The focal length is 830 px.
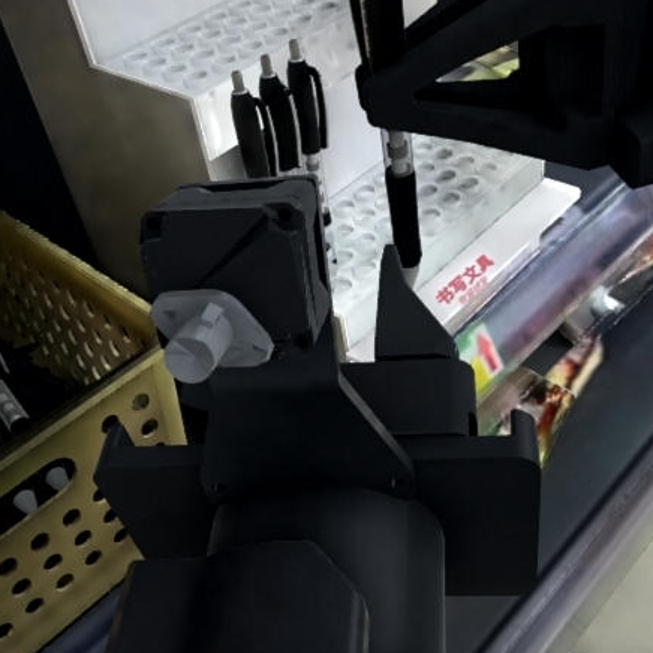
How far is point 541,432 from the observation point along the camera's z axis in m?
0.723

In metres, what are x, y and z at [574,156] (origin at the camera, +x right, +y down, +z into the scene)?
(0.080, -0.055, 0.268)

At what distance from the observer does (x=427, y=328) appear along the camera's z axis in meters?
0.206

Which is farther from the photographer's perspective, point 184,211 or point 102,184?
point 102,184

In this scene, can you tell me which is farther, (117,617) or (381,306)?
(381,306)

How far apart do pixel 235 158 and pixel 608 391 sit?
51.7 centimetres

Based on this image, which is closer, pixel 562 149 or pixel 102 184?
pixel 562 149

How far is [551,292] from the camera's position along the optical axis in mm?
517

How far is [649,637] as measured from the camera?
0.785 m

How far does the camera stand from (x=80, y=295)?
0.389 m

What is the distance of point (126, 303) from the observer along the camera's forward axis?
0.353m

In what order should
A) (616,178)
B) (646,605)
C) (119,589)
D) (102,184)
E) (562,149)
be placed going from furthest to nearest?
1. (646,605)
2. (616,178)
3. (102,184)
4. (119,589)
5. (562,149)

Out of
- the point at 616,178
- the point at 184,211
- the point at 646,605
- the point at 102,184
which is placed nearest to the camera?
the point at 184,211

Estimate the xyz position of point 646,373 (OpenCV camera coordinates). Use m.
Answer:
(0.311, 0.046, 0.798)

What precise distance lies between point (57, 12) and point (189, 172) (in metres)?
0.097

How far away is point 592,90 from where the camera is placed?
259 millimetres

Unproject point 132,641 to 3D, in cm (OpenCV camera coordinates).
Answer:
(-3.8, 6.2, 16.5)

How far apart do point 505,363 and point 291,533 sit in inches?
13.29

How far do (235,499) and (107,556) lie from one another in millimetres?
202

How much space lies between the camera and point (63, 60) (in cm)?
42.7

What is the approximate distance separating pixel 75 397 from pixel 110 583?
0.113 metres

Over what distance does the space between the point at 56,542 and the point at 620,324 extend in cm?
66.7

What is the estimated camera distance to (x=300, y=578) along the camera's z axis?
0.160m
